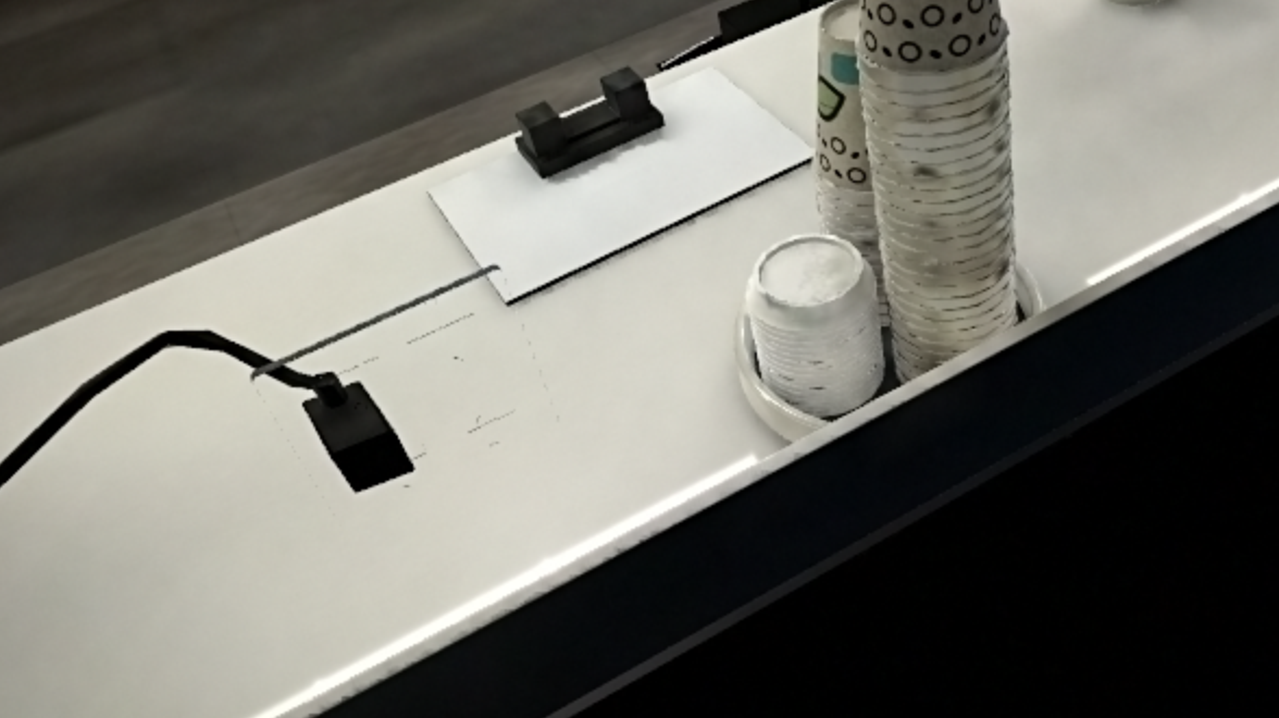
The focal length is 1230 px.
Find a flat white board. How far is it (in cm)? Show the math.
Location: (614, 188)
Opposite edges: (467, 248), (763, 107)
Size in pixels = √((763 − 467)² + (248 − 107)²) = 328 px
Physical size ≈ 30.7 cm
Distance from the camera = focal length × physical size ÷ size in pixels = 1230 × 30.7 ÷ 328 = 115.1 cm
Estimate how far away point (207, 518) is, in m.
0.885
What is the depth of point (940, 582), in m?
0.885
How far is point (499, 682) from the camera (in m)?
0.692
